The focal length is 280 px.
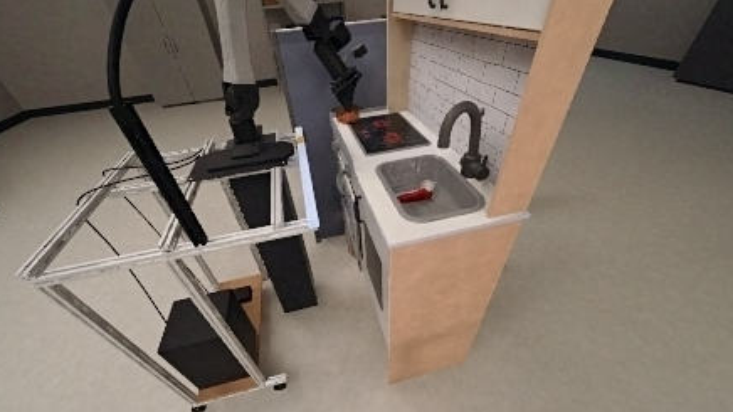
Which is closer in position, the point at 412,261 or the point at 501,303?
the point at 412,261

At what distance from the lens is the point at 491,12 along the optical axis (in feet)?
1.467

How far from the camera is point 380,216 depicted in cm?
54.9

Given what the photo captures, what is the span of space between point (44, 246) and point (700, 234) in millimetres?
2378

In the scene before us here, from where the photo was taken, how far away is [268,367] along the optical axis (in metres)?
0.961

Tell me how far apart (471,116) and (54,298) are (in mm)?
848

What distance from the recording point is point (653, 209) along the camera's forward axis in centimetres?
155.3

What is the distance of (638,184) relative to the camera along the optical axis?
1.742 m

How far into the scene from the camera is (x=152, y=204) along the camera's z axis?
180.9cm

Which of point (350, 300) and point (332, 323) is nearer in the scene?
point (332, 323)

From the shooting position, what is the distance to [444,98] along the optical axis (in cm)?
75.0

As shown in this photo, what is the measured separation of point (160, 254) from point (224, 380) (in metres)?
0.591

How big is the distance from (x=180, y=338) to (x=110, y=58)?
0.675 metres

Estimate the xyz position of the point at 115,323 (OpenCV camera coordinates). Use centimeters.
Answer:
(-107.4, 50.5, 111.7)

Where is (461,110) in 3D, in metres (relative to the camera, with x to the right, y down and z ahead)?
(0.175, -0.176, 0.524)

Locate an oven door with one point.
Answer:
[345,194]

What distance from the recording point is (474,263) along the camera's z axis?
604 mm

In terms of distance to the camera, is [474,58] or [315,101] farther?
[315,101]
